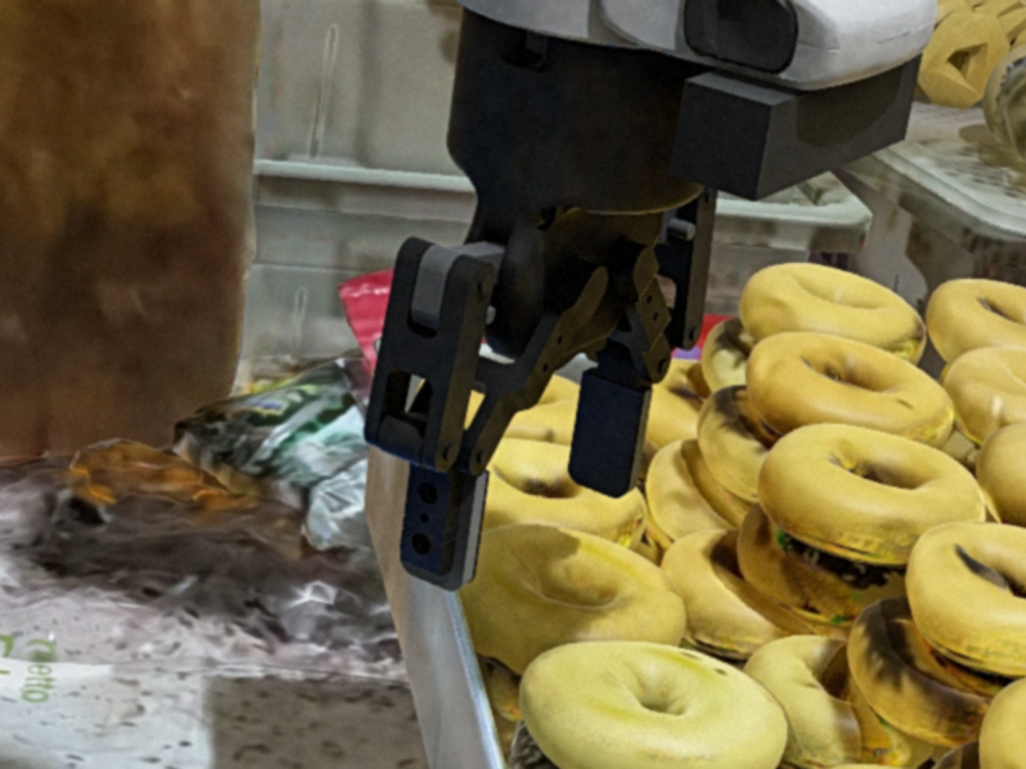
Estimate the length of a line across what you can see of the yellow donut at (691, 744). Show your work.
Real size ~ 8.2 cm
Edges: (519, 705), (786, 741)
Size in the image = sqrt((786 - 519)**2 + (741 - 705)**2) = 269 px
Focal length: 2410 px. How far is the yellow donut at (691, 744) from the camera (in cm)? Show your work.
Distance = focal length * real size / size in the image = 2410 * 8.2 / 269 = 73.5 cm
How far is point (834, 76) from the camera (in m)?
0.600
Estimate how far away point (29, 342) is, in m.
1.297
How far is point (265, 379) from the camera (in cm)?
142.9
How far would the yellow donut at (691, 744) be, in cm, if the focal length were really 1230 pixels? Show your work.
Distance = focal length * real size / size in the image = 1230 * 8.2 / 269 = 37.5 cm
